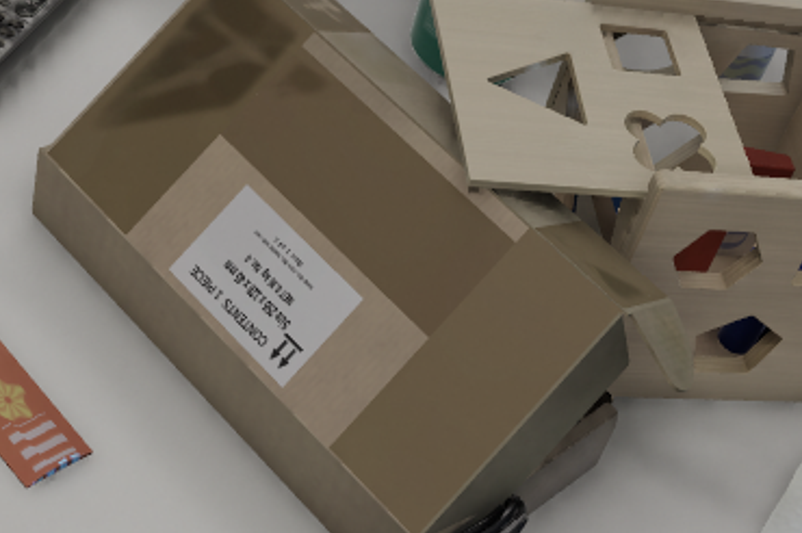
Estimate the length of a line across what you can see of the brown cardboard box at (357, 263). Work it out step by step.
Physical size ≈ 27.0 cm
Endpoints: (148, 39), (566, 487)
Size in pixels = √((566 - 148)² + (487 - 39)²) = 613 px
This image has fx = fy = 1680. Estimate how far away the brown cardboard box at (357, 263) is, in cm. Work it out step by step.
Depth = focal length · physical size / size in pixels = 1680 · 27.0 / 613 = 74.0 cm
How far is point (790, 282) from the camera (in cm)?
75.6
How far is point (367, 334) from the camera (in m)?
0.684
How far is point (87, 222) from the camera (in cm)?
74.1
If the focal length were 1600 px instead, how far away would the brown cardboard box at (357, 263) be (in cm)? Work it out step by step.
Depth = focal length · physical size / size in pixels = 1600 · 27.0 / 613 = 70.5 cm
